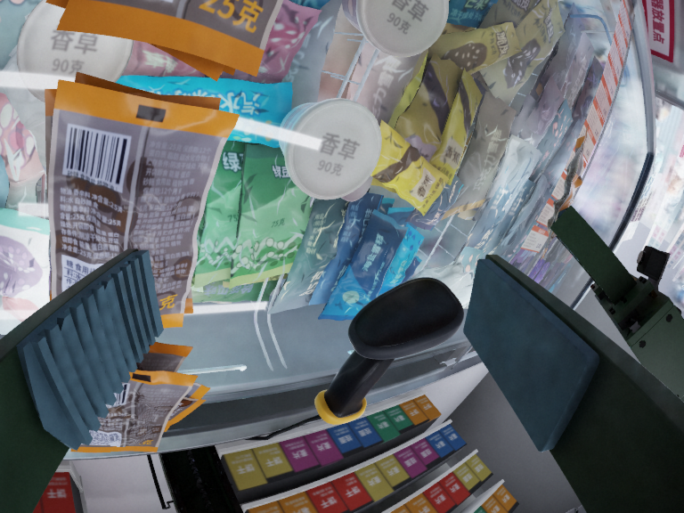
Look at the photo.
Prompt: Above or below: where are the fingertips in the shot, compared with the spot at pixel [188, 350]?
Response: above

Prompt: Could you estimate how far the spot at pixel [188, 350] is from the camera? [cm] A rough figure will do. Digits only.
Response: 20

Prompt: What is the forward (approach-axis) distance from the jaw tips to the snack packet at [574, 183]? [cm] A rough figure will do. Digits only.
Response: 14

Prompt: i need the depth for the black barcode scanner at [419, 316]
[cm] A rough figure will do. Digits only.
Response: 25

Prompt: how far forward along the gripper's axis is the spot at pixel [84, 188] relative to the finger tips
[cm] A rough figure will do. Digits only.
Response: 3

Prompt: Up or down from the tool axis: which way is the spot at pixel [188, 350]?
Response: down

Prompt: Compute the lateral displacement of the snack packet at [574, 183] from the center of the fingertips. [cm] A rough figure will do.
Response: right 20

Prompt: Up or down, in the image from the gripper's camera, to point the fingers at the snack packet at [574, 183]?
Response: up

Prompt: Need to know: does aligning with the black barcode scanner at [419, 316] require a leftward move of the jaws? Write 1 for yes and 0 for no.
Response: 0

